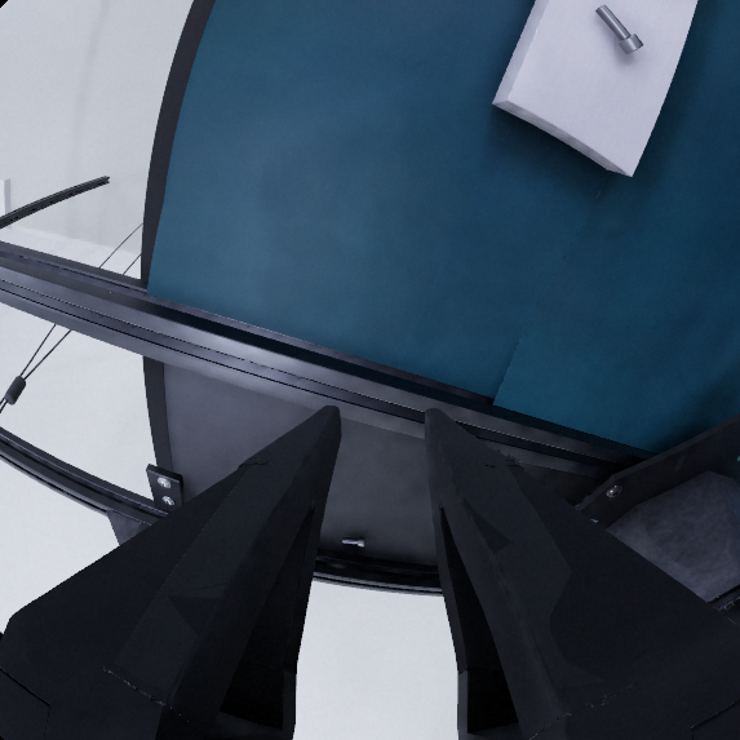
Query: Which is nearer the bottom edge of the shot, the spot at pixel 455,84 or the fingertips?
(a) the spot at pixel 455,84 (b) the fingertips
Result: (b)
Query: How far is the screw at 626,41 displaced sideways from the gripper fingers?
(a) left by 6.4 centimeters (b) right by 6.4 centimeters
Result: (b)
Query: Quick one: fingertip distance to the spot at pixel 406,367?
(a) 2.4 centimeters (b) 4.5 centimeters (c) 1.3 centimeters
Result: (b)
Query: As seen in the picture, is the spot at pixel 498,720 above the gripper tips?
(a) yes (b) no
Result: (b)
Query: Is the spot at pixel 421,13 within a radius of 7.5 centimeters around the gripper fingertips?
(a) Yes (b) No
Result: (b)
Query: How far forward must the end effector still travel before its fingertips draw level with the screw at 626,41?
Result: 2.8 centimeters
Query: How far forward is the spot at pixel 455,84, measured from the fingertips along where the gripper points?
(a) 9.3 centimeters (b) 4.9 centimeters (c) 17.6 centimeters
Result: (b)
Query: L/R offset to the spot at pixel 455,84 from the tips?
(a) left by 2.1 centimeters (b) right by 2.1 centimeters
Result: (b)
